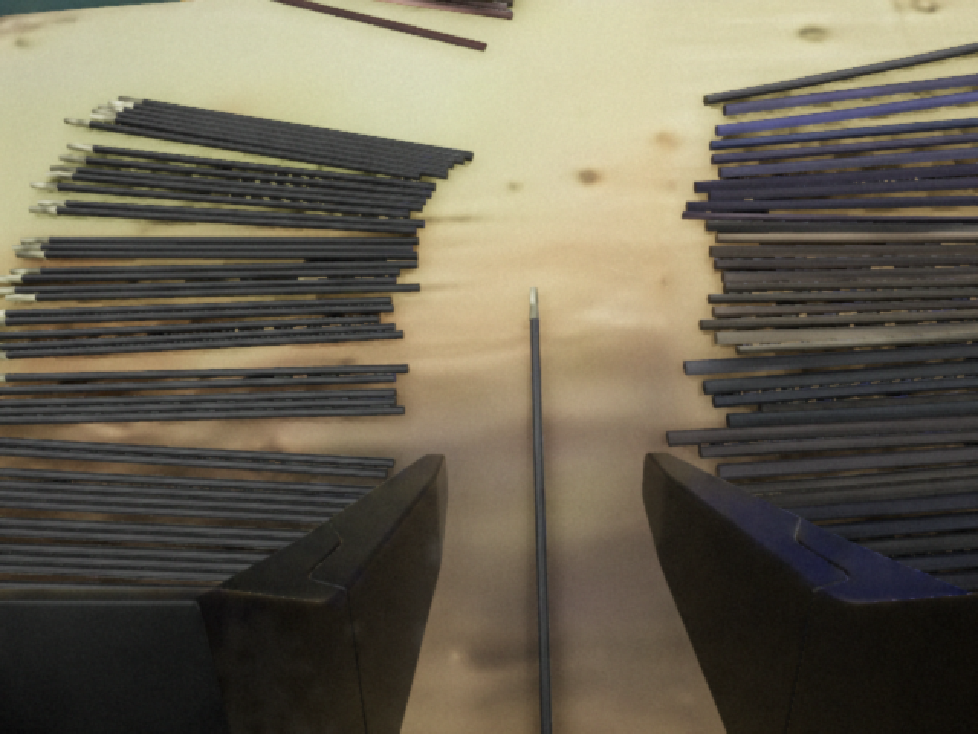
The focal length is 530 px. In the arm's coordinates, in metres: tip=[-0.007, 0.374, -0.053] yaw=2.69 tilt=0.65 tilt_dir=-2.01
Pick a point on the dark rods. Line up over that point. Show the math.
Dark rods: pixel (865, 184)
Spot straight below the gripper: (538, 494)
Offset right in the picture ≈ 0.104 m
Offset up in the picture ≈ 0.093 m
Picture right, in the arm's axes = (cos(yaw), sin(yaw)) = (cos(2.69), sin(2.69)) = (-0.900, 0.436)
Picture up, in the arm's axes = (-sin(yaw), cos(yaw)) = (-0.436, -0.900)
Move = offset right × picture right + offset up × picture up = 0.104 × (-0.900, 0.436) + 0.093 × (-0.436, -0.900) = (-0.134, -0.038) m
Goal = tip + move = (-0.007, 0.374) + (-0.134, -0.038) = (-0.141, 0.336) m
Distance to move = √((-0.134)² + (-0.038)²) = 0.139 m
Lined up already (within 0.02 m)? 0.139 ≥ 0.02, so no
